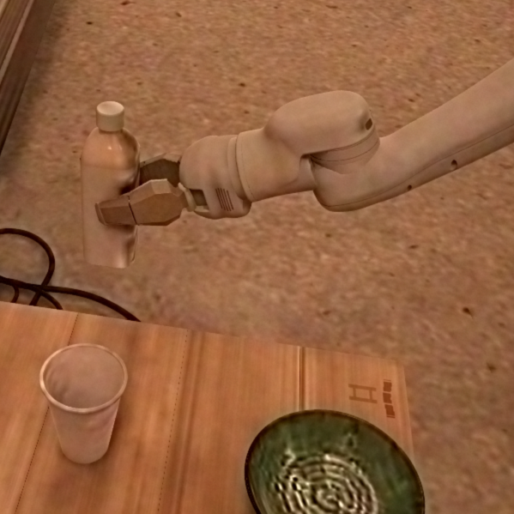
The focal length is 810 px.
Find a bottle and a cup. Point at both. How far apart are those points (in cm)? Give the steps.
Bottle: at (119, 247), depth ~ 95.0 cm
Cup: at (93, 382), depth ~ 97.6 cm
Difference in the image plane ~ 16.7 cm
Depth difference = 97.6 - 95.0 = 2.6 cm
Total distance = sqrt(difference in the image plane**2 + depth difference**2) = sqrt(16.7**2 + 2.6**2) = 16.9 cm
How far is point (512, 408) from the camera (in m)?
1.639
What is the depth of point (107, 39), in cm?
280.4
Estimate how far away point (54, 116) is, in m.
2.395
